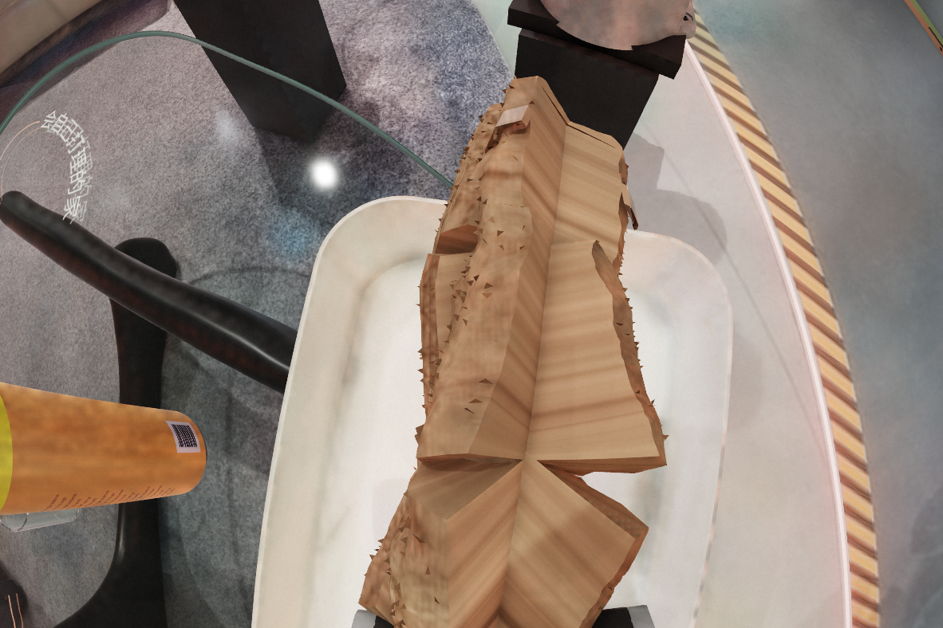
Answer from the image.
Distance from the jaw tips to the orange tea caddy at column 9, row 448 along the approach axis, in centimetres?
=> Around 3.4 cm
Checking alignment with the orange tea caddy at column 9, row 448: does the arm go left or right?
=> Left
